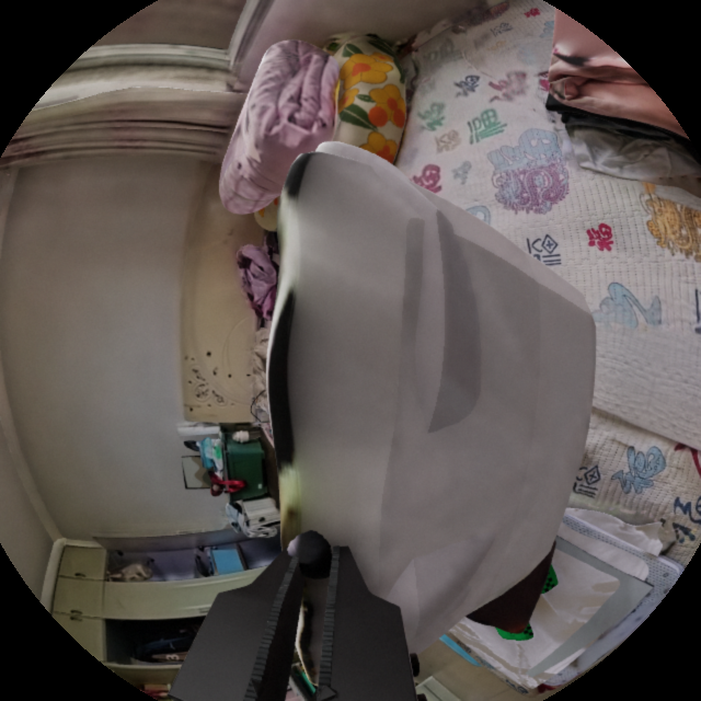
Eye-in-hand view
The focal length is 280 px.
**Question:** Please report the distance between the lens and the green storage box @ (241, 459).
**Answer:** That's 1594 mm.

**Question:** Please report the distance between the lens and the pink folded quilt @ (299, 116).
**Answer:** That's 487 mm.

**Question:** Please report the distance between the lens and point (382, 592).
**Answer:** That's 63 mm.

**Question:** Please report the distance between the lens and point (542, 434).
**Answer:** That's 112 mm.

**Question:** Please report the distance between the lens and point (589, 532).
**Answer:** That's 240 mm.

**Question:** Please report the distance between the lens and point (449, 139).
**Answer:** That's 471 mm.

